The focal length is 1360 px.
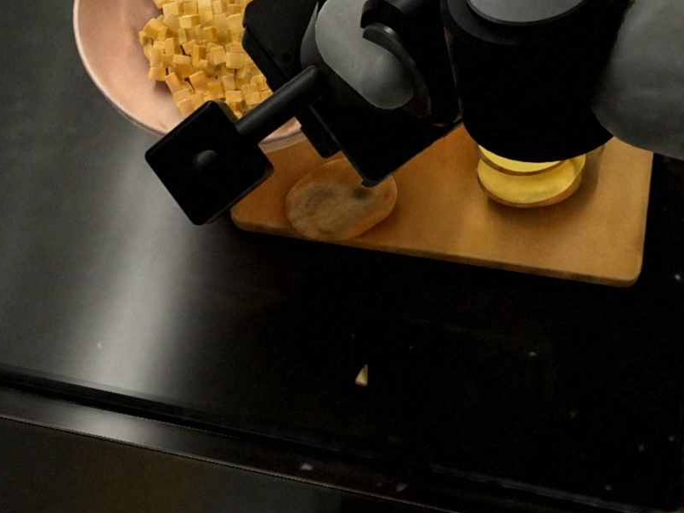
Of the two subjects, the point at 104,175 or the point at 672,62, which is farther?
the point at 104,175

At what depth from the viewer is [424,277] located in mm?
788

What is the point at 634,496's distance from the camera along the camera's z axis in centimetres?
73.1

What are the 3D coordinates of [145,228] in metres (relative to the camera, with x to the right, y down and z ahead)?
(-0.117, -0.017, 0.805)

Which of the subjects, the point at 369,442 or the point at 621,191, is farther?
the point at 621,191

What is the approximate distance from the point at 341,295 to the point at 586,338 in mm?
141

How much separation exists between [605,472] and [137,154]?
1.094 ft

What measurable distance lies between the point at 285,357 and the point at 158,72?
0.175 metres

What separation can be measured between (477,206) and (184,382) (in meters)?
0.198

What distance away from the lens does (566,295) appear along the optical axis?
78.1 cm

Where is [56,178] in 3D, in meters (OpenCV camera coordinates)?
(-0.173, -0.047, 0.820)

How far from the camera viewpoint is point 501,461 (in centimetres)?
74.0

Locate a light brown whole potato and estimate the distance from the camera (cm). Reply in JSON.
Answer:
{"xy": [323, 200], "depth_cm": 76.9}

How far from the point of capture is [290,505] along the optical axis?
0.807m

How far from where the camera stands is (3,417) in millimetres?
771

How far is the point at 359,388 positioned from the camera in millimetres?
759

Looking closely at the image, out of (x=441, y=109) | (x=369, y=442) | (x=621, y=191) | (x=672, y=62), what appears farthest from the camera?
(x=621, y=191)

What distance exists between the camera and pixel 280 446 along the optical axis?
2.498 ft

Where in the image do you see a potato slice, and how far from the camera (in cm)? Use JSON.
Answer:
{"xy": [546, 189], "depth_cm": 78.0}
